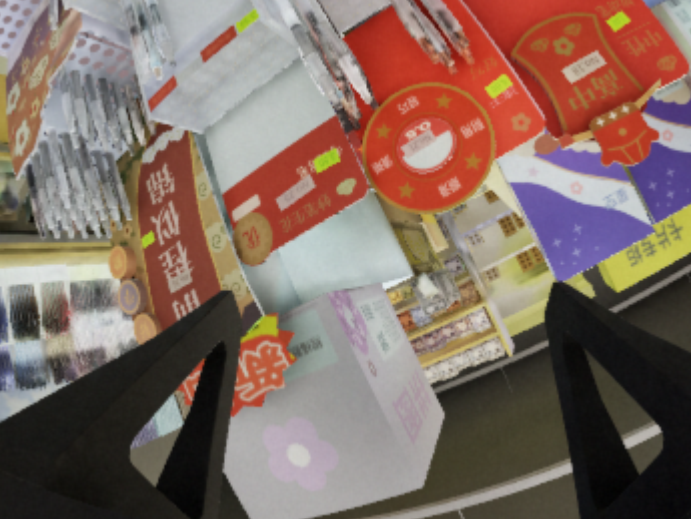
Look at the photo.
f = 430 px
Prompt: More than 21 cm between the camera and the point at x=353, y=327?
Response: yes

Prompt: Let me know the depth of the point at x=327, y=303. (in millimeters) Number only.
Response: 397

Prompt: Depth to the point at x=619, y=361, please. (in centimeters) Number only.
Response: 7.3

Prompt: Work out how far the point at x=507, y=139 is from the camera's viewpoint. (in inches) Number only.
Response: 12.4

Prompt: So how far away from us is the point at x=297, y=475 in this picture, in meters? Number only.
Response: 0.409

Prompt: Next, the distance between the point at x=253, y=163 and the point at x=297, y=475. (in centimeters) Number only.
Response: 31.8

